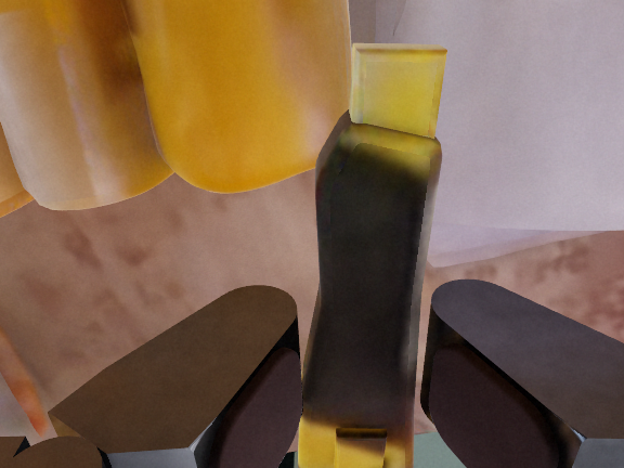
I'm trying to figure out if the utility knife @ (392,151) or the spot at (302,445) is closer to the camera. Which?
The utility knife @ (392,151)

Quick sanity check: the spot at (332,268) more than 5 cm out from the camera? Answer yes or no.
Yes

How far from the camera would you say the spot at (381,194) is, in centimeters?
9.7 cm

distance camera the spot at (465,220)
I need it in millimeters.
239 mm

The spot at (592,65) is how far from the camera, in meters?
0.161 m

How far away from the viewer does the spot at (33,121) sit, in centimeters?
20.5 cm

